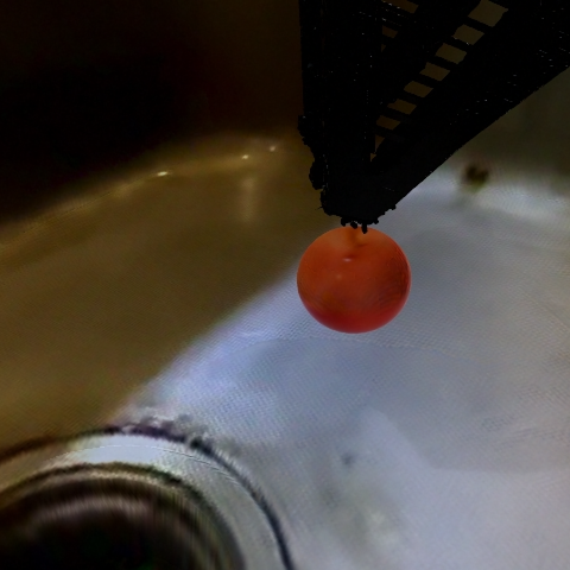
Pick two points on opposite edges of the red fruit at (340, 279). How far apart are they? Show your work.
True size ≈ 3.9 cm
Edges: (296, 279), (412, 279)
Size in pixels = 412 - 296 = 116 px
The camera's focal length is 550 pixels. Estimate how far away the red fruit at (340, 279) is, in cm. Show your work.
Distance = focal length × true size / size in pixels = 550 × 3.9 / 116 = 18.5 cm
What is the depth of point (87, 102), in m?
0.283
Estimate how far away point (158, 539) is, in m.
0.159
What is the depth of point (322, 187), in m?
0.142
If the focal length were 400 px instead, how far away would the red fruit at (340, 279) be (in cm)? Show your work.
Distance = focal length × true size / size in pixels = 400 × 3.9 / 116 = 13.4 cm
